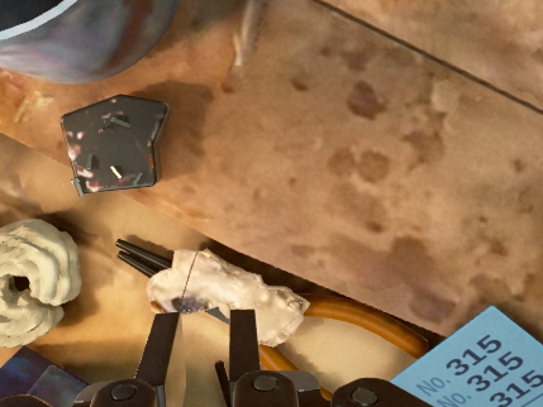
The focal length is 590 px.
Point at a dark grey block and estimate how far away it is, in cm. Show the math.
Location: (129, 161)
Opposite edges: (67, 150), (161, 136)
Apparent size = sqrt((161 - 67)^2 + (150 - 136)^2) = 95 px
Physical size: about 3.8 cm
Depth = focal length * physical size / apparent size = 590 * 3.8 / 95 = 23.6 cm
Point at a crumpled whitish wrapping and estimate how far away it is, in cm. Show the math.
Location: (179, 291)
Opposite edges: (157, 273), (303, 318)
Apparent size = sqrt((303 - 157)^2 + (318 - 273)^2) = 153 px
Physical size: about 7.0 cm
Depth = focal length * physical size / apparent size = 590 * 7.0 / 153 = 27.0 cm
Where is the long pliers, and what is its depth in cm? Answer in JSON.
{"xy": [414, 341], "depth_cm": 27.8}
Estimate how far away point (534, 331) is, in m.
0.26
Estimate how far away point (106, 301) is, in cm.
28.7
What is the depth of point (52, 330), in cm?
28.8
